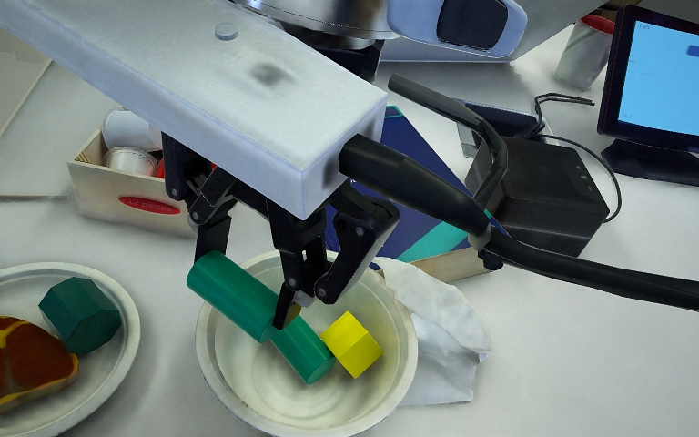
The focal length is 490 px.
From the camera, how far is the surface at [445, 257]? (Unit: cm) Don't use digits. Forty-five centimetres
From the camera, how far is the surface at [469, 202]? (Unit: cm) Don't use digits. Eleven centimetres
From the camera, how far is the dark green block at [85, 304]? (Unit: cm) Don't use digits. Thirty-four centimetres
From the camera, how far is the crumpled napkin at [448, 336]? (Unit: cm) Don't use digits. Forty-three centimetres
